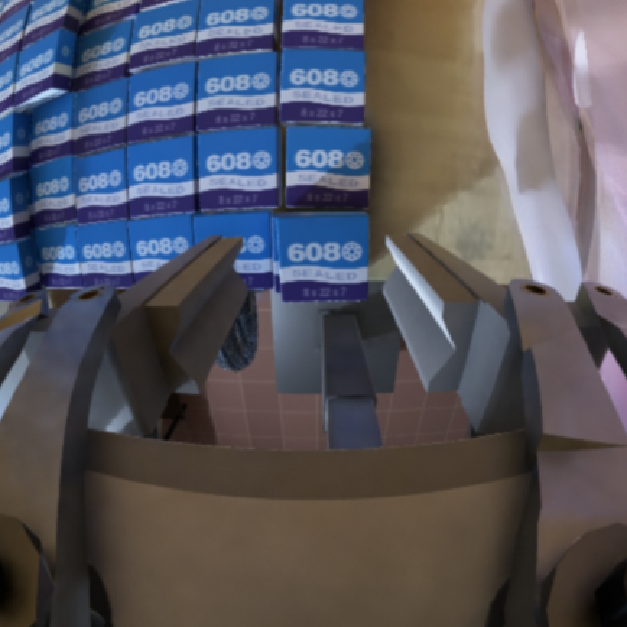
1. The surface at 202,182 is on the left or the right of the end effector? Answer in a sentence.
With respect to the fingers, the surface at 202,182 is located on the left.
2. The surface at 457,19 is on the left or the right of the end effector? Answer in a sentence.
With respect to the fingers, the surface at 457,19 is located on the right.
3. The surface at 452,2 is on the left or the right of the end effector? Answer in a sentence.
With respect to the fingers, the surface at 452,2 is located on the right.
4. How far are the gripper fingertips from the stacked blue box at 337,174? (in centimeters) Answer in a sentence.
The gap between the jaw tips and the stacked blue box at 337,174 is about 4.4 centimetres.
5. How should I move — left/right, up/down — so the gripper aims at the blue box at 322,269? (in centimeters) Answer in a sentence.
In the plane perpendicular to the gripper's axis, the tool must move to align with the blue box at 322,269 by 0.3 centimetres right and 0.7 centimetres down.
